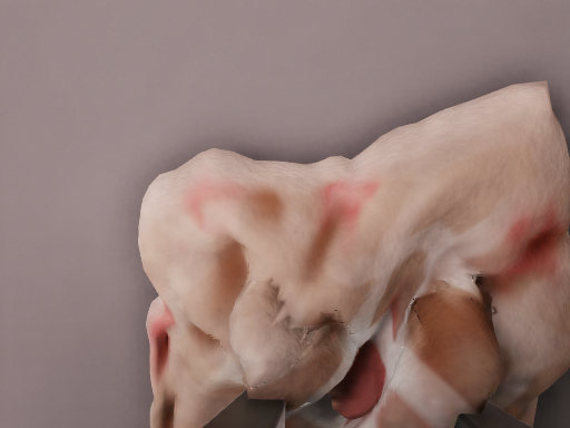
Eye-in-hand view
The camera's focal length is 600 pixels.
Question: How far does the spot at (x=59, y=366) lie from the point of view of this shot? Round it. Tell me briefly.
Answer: The spot at (x=59, y=366) sits about 14 centimetres away.

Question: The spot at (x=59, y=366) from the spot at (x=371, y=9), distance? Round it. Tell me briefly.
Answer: ~10 centimetres

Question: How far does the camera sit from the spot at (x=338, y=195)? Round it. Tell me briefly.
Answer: It's about 11 centimetres away.

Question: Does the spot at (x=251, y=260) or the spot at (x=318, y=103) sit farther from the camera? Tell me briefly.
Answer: The spot at (x=318, y=103) sits farther back.

